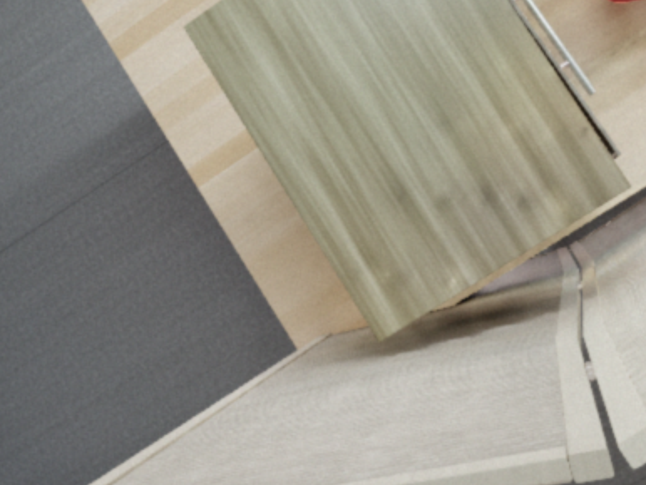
### Which is at a greater distance from the camera, the surface at (357, 32) or the surface at (111, 178)?
The surface at (111, 178) is deeper.

### From where this photo was taken, how far away is the surface at (79, 126)?
2.51 m, roughly.

### depth from camera for the surface at (37, 114)
It's roughly 2.53 m from the lens.

### What's the depth of the surface at (49, 326) in this frame?
Somewhere near 2.55 m.

### How far into the scene is the surface at (161, 413), counting from the camera?
Somewhere near 2.50 m.

### Quick check: how far is the surface at (79, 126) from the surface at (37, 114)?
Roughly 0.11 m.

### Distance, the surface at (357, 32) to the surface at (111, 178)?
Roughly 1.50 m in a straight line.

